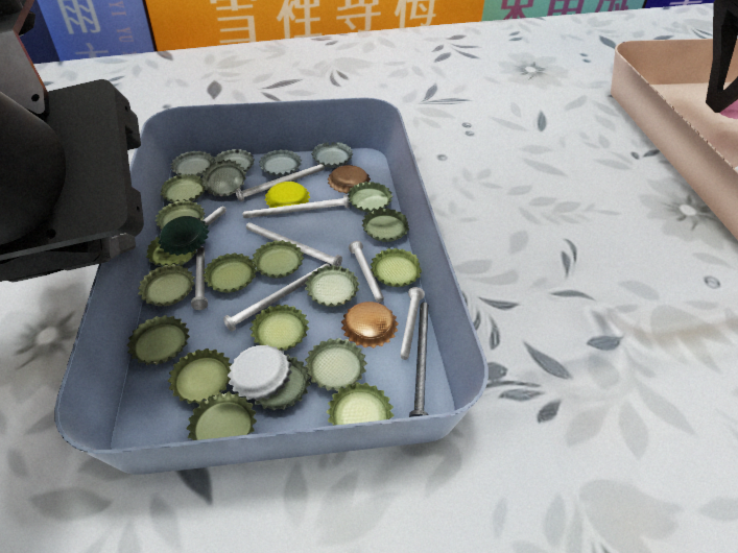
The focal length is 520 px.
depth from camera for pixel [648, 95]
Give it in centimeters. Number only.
42.2
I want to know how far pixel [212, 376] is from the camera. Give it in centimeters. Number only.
26.9
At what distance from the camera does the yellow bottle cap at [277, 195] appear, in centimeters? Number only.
36.3
